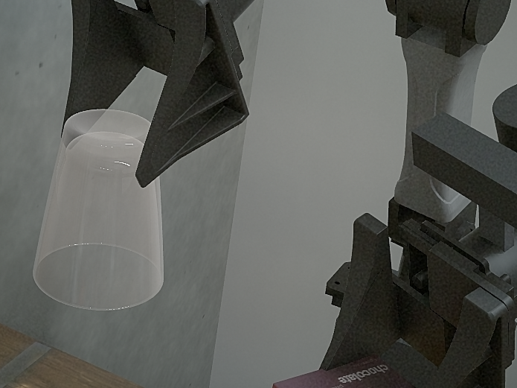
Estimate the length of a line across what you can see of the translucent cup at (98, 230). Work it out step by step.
Actual span ≈ 12.3 cm
Endpoints: (98, 109), (98, 310)
Apparent span = 310 - 109 = 201 px
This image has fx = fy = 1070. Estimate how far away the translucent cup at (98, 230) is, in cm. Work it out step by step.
Distance from the camera = focal length × actual span / apparent span = 1070 × 12.3 / 201 = 65.5 cm
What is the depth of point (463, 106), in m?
0.99
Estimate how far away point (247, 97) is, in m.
1.85
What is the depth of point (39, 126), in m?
1.30
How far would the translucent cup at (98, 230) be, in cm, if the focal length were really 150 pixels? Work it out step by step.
Distance from the camera = focal length × actual span / apparent span = 150 × 12.3 / 201 = 9.2 cm
